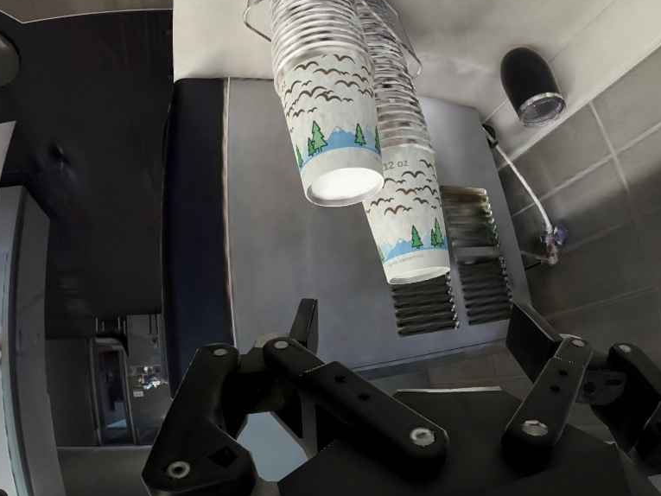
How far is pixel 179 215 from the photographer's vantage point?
0.442 metres

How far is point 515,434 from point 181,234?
43.1 centimetres

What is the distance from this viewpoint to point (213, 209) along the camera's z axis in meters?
0.457

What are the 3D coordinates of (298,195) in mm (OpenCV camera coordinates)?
(-42, -68, 496)

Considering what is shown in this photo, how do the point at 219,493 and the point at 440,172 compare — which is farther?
the point at 440,172

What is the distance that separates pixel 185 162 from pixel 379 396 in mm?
455

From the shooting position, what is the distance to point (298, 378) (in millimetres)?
97

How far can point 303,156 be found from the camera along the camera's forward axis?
0.888 ft

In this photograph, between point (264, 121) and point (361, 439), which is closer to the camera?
point (361, 439)

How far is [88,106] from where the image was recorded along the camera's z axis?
154.3 cm

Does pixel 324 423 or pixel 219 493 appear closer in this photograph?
pixel 219 493

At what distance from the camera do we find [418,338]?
478mm

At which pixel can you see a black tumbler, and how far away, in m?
(521,72), 0.487 m

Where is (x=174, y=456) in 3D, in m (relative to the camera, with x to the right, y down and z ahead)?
(-0.034, 0.043, 0.068)

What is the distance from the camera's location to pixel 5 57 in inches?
41.07

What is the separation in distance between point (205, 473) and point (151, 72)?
1.796 metres

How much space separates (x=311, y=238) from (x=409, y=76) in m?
0.227

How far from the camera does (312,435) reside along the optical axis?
97 millimetres
